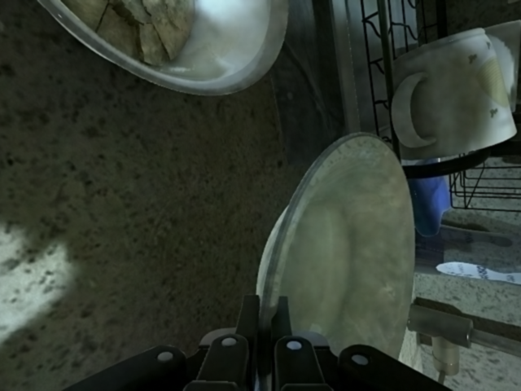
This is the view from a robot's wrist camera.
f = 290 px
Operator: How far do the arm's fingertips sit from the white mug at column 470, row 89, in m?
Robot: ~0.254 m
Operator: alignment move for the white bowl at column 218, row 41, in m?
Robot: 0.033 m left, 0.151 m up
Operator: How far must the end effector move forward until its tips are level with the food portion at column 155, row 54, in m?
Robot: ~0.040 m
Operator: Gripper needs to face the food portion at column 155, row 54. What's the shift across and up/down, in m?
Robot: 0.066 m left, 0.135 m up
